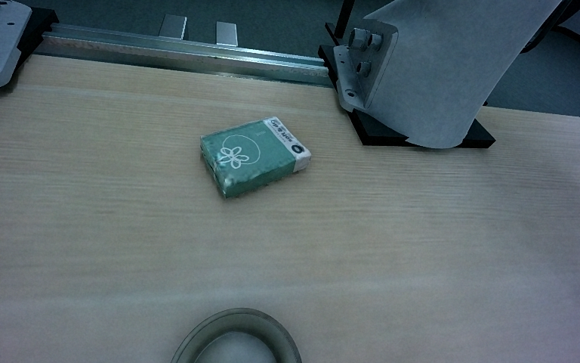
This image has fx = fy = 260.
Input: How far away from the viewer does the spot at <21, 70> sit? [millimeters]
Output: 249 millimeters
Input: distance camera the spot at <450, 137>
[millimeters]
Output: 278 millimeters
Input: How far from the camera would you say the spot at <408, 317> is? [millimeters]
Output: 171 millimeters
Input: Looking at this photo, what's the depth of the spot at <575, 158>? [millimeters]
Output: 350 millimeters
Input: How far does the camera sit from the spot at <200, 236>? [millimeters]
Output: 179 millimeters
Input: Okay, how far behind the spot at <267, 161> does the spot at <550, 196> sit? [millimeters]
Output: 78 millimeters
